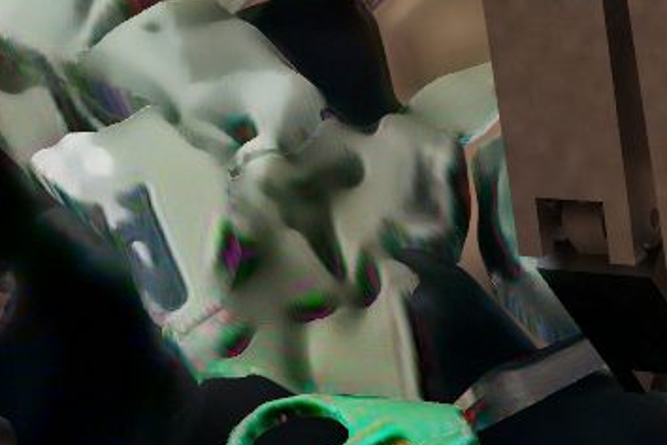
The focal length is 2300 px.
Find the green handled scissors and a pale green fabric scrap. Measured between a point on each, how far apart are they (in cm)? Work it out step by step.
Green handled scissors: pixel (513, 383), depth ~ 62.7 cm
Pale green fabric scrap: pixel (179, 214), depth ~ 63.8 cm
Gap in the image plane ~ 10.4 cm
Depth gap = 63.8 - 62.7 = 1.1 cm
Distance = sqrt(gap in the image plane**2 + depth gap**2) = sqrt(10.4**2 + 1.1**2) = 10.5 cm
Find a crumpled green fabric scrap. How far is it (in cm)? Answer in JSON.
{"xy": [347, 276], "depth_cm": 63.9}
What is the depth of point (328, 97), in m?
0.670
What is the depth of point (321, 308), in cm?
63.8
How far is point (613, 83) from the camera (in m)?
0.517
